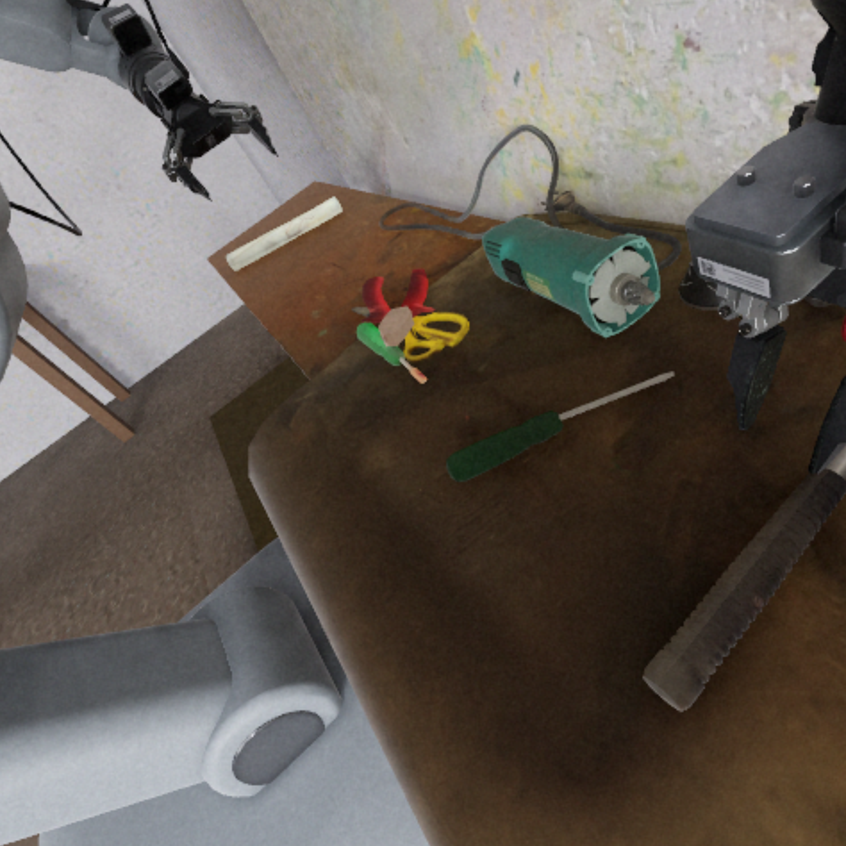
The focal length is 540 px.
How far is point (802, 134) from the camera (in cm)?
17.8
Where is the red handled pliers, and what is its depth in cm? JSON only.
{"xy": [395, 332], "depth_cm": 58.8}
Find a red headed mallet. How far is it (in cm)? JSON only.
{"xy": [775, 550], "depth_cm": 27.7}
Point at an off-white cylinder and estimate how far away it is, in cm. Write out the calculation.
Pixel: (293, 231)
Edge pixels: (228, 264), (340, 203)
Apparent size = sqrt((340 - 228)^2 + (264 - 203)^2) = 128 px
Actual size: about 26.4 cm
Depth = focal length * actual size / apparent size = 540 * 26.4 / 128 = 111.4 cm
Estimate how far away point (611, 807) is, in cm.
25.7
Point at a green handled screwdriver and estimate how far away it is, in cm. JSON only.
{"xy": [463, 461], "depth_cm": 42.4}
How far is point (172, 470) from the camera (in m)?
1.788
